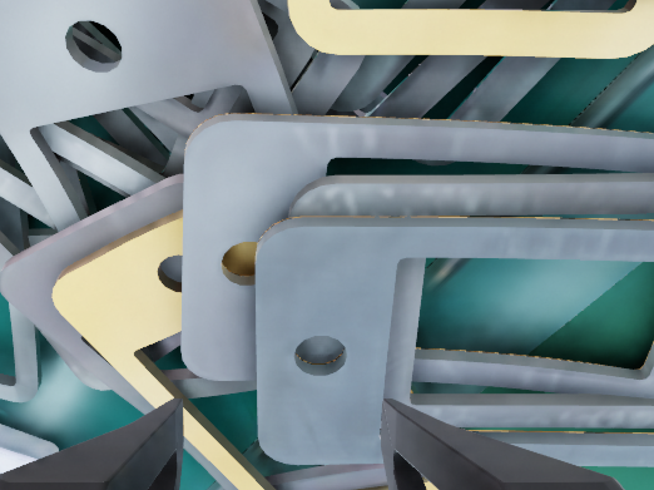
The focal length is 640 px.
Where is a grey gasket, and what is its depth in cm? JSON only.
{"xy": [509, 189], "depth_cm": 18.1}
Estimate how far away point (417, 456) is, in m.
0.135
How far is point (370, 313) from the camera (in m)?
0.195
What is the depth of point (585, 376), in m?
0.219
